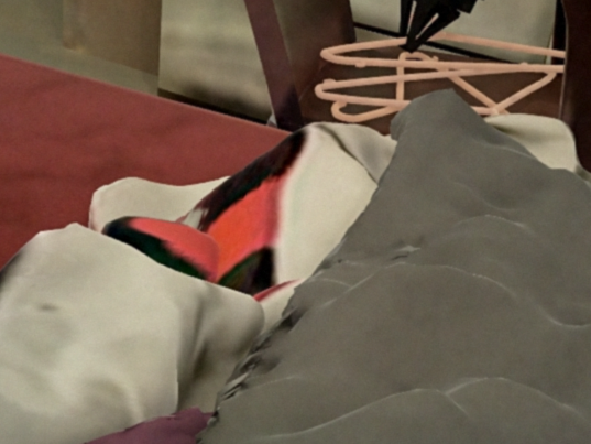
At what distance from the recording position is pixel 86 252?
1.036 ft

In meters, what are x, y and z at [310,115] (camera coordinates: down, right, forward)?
(-0.126, 0.018, 1.224)

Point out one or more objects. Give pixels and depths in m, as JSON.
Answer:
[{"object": "peach hanger", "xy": [337, 50], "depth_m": 1.242}]

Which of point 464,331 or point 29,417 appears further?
point 464,331

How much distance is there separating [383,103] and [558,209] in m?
0.806

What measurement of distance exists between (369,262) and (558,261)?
0.239ft

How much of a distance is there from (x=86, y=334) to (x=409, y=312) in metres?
0.094

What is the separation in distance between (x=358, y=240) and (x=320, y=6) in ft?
3.402

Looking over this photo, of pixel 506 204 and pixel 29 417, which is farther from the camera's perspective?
pixel 506 204

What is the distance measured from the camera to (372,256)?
1.297ft

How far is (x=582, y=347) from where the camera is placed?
29.3 cm

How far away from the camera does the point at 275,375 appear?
286 millimetres

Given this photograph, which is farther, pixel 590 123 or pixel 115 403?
pixel 590 123

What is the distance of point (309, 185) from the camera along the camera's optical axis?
1.522ft

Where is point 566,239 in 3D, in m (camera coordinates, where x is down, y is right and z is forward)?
(0.007, 0.109, 0.415)

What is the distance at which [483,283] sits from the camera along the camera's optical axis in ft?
1.057

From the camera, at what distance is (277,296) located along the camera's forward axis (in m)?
0.361

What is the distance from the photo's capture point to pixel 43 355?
26.7 cm
